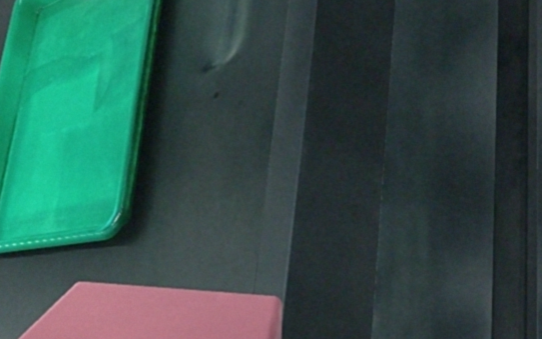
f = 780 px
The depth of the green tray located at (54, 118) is 82.9 cm.
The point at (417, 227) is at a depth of 130.8 cm.
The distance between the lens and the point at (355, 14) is 57.9 cm.
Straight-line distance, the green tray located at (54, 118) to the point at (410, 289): 68.0 cm.
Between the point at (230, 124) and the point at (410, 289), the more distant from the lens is the point at (410, 289).
